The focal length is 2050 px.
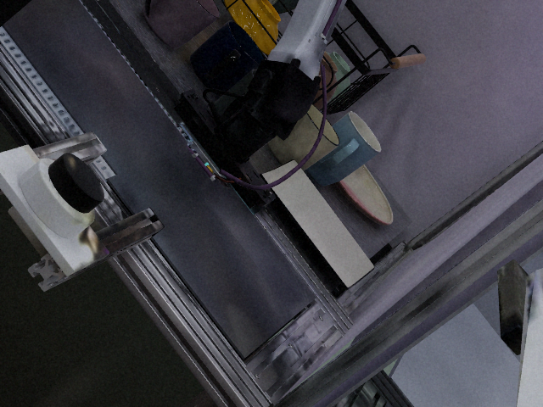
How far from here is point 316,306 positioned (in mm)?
2890

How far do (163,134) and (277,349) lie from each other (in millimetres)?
355

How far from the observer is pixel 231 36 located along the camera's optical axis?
10.217ft

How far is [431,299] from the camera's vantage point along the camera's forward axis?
2.626 metres

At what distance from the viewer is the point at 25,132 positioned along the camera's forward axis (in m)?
2.445

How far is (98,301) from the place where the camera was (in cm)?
437.1

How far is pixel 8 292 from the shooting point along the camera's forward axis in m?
4.030

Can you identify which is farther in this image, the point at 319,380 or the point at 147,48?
the point at 147,48

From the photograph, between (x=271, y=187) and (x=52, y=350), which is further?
(x=52, y=350)

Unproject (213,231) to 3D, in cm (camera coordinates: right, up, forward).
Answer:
(-7.7, -3.7, 272.1)

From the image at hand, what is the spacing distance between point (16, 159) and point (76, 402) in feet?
5.926

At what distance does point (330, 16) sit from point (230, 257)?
43.5cm

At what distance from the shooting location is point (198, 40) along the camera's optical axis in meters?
3.281

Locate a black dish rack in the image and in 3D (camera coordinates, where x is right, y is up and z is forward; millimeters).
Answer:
(366,70), at (155, 218, 3369)

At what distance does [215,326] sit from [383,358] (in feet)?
0.839

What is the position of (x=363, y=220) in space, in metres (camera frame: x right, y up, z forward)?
(0.152, -0.029, 3.400)

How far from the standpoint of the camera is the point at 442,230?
3665 mm

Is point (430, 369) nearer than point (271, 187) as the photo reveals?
No
